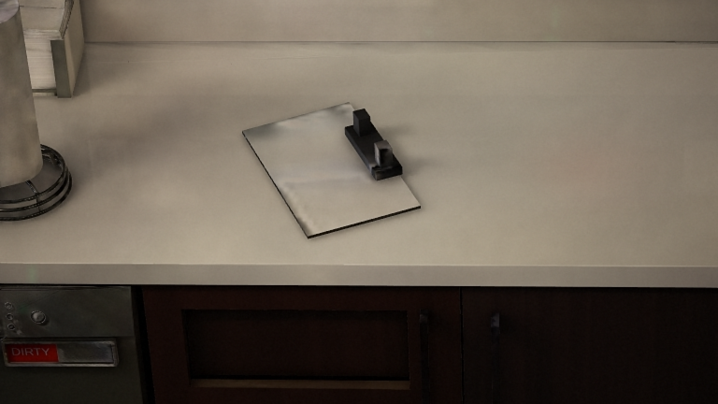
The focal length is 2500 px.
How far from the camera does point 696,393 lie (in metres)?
3.752

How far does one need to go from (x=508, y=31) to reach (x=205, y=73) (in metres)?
0.498

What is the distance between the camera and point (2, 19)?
360.1 cm

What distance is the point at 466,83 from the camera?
13.114ft

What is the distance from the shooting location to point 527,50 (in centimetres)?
406.8

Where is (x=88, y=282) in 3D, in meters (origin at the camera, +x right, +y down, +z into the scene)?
(-0.399, 0.119, 3.683)

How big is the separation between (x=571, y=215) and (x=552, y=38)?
470 millimetres

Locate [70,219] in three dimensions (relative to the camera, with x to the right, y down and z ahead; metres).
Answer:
(-0.433, 0.026, 3.749)

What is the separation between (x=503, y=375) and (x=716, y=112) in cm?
54.7

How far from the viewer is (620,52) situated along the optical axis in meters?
4.051

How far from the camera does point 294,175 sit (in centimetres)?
380.6

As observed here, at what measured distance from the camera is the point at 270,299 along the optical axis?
369.4 cm

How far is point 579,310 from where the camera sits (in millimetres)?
3671

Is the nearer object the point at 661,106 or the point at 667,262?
the point at 667,262

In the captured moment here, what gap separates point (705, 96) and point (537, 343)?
522 millimetres
